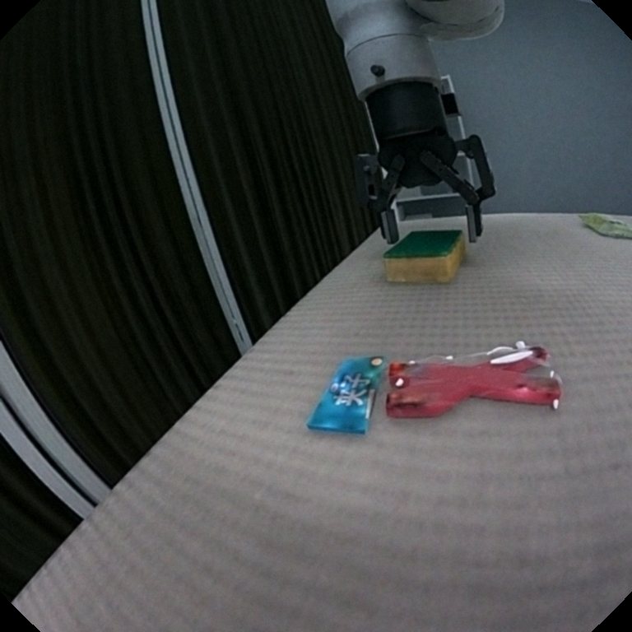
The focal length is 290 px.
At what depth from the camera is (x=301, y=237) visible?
823mm

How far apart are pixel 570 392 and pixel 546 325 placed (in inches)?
2.61

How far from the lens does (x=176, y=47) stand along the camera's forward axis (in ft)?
1.563

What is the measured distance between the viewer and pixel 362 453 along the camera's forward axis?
0.385ft

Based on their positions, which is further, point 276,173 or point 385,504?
point 276,173

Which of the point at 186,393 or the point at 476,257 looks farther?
the point at 186,393

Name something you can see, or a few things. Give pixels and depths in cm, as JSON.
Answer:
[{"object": "green snack packet", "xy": [591, 219], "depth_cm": 28.9}, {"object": "candy packet", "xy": [382, 406], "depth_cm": 13.2}]

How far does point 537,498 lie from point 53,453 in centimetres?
39.4

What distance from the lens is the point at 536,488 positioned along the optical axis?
2.87 inches

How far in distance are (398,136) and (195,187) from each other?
58.7 cm

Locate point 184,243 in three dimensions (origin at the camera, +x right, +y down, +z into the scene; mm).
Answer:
(-308, -169, 616)

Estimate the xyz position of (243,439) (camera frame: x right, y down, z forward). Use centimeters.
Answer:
(-3.9, 6.6, 14.2)

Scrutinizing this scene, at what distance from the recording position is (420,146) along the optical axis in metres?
0.229

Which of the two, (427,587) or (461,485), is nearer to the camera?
(427,587)

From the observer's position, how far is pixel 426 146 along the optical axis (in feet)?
0.740

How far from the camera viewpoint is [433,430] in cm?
11.7

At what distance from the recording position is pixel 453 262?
0.257 metres

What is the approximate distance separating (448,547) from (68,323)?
0.409 metres
